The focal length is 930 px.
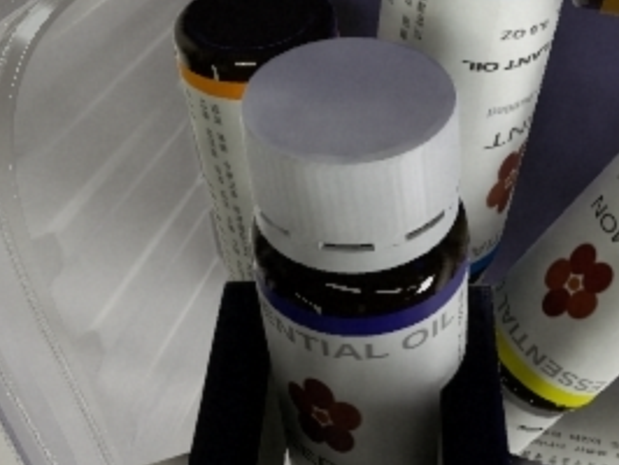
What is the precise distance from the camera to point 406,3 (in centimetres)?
11.5

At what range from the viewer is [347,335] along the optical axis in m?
0.096

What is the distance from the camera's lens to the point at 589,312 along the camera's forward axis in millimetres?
133

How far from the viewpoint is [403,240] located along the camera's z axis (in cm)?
8.9

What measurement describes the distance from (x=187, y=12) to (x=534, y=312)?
0.222ft

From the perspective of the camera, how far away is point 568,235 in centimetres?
13.5

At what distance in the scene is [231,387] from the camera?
0.362ft

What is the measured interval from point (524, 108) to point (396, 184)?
48 mm

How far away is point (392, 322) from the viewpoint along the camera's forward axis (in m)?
0.095

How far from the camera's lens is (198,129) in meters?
0.140

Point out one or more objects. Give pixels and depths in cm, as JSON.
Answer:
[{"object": "small bottle", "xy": [373, 447], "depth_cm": 11.0}]

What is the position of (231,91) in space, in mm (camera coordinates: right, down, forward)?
(-11, -20, 130)

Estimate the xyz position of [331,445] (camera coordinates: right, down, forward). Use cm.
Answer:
(0.3, 2.5, 11.2)
